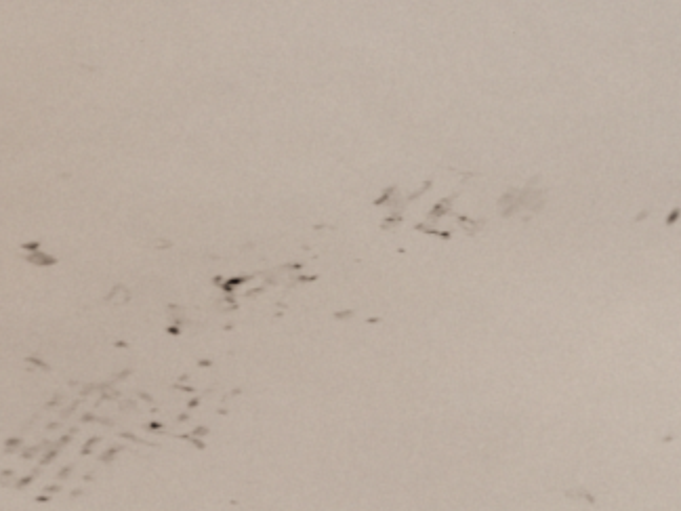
Camera-to-pixel (448, 200) range?
[a] 587mm
[b] 4538mm
[c] 2295mm
[d] 1161mm
d
How far back from the lens is pixel (312, 221)?
[a] 2351mm
[b] 279mm
[c] 1155mm
[d] 568mm
c
What is the depth value of pixel (211, 276)?
[a] 2094mm
[b] 3842mm
[c] 1141mm
c
Work out how far pixel (383, 19) is from the camera's viewpoint.
[a] 1213mm
[b] 1961mm
a
How far does pixel (181, 360) lie from the point of view of this shot?
[a] 581mm
[b] 301mm
[c] 1119mm
c
For this image, is pixel (461, 207) less than 2000mm away from the camera?
[a] No
[b] Yes
b
dist pixel (448, 200) to pixel (383, 19)?
[a] 63mm
[b] 127mm
a
Give me the direct distance from pixel (446, 45) to pixel (461, 207).
[a] 26mm
[b] 237mm
[c] 114mm
[d] 55mm
d
